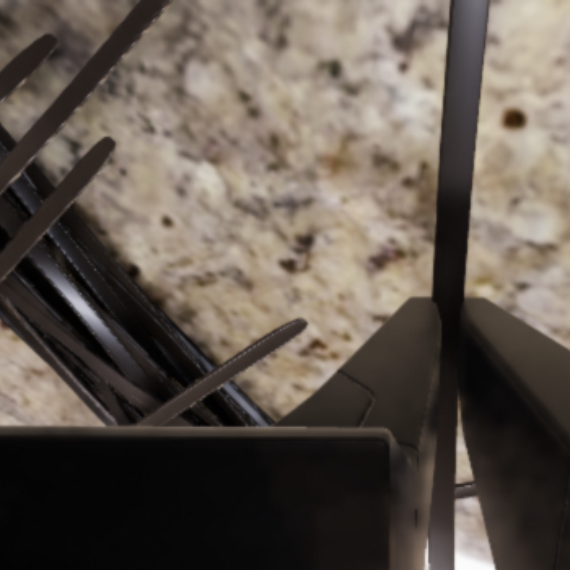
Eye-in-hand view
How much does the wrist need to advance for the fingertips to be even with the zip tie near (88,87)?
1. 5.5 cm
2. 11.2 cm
1

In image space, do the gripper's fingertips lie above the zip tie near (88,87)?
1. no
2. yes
1

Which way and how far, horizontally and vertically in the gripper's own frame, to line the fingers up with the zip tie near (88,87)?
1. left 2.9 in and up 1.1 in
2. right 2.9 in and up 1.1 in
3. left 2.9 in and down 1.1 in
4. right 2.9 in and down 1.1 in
1

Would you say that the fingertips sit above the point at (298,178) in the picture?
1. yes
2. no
2

